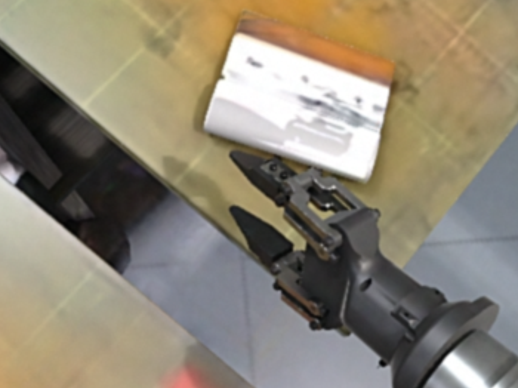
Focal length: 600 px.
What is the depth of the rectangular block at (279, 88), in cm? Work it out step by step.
Actual span ≈ 14.6 cm
Edges: (223, 69), (381, 122)
Span in pixels = sqrt((381 - 223)^2 + (122 - 69)^2) = 167 px
Distance = focal length * actual span / span in pixels = 600 * 14.6 / 167 = 52.5 cm
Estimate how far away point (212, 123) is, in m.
0.500
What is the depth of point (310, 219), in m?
0.345
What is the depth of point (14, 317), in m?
0.473
